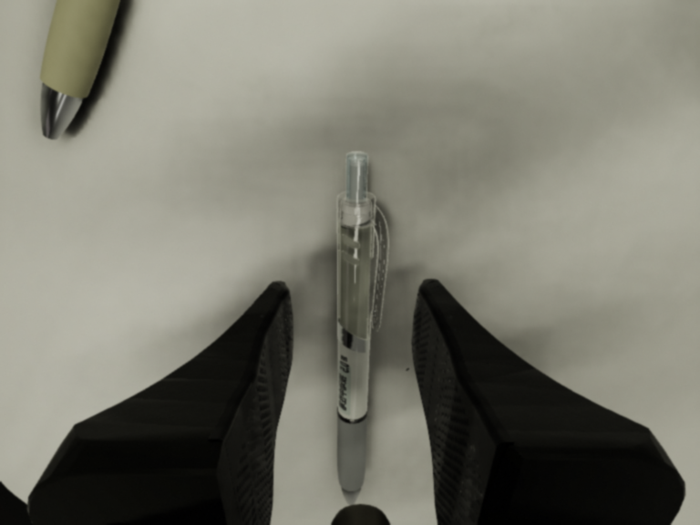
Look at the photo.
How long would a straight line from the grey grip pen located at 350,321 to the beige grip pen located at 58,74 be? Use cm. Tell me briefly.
It's about 10.1 centimetres.
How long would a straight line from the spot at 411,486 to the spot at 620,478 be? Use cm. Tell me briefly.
It's about 16.0 centimetres.
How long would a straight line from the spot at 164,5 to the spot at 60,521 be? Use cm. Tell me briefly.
It's about 11.1 centimetres.
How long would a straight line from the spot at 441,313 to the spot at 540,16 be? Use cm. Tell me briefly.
It's about 7.8 centimetres.
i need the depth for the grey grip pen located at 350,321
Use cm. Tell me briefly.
Around 13.9 centimetres.
